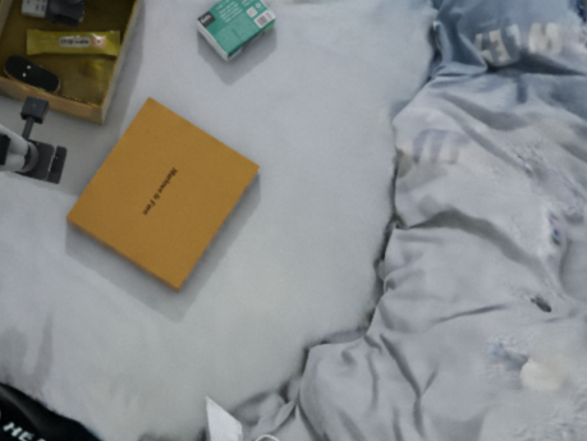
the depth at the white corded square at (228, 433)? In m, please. Roughly 4.39 meters.
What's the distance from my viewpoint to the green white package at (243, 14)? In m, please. Roughly 4.59 meters.
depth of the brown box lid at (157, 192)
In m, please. Roughly 4.49 meters.
